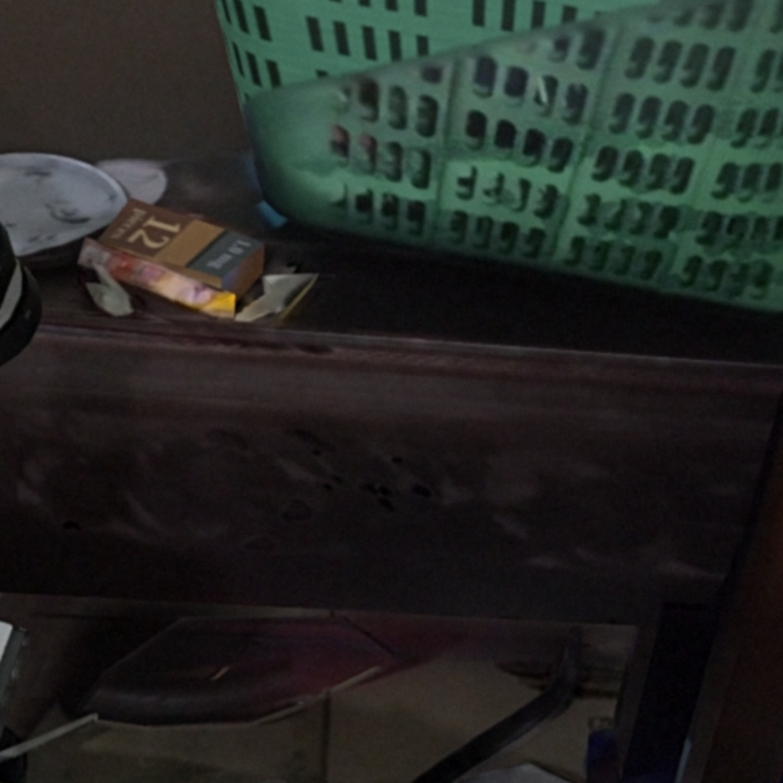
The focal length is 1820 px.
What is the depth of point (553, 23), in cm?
90.9
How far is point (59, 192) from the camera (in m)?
1.055
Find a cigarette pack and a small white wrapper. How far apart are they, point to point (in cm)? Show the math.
Cigarette pack: pixel (205, 264), depth ≈ 97.9 cm
Small white wrapper: pixel (271, 302), depth ≈ 97.9 cm
Gap in the image plane ≈ 4.1 cm
Depth gap = 97.9 − 97.9 = 0.0 cm
Total distance = √(gap in the image plane² + depth gap²) = √(4.1² + 0.0²) = 4.1 cm
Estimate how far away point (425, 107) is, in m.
0.960
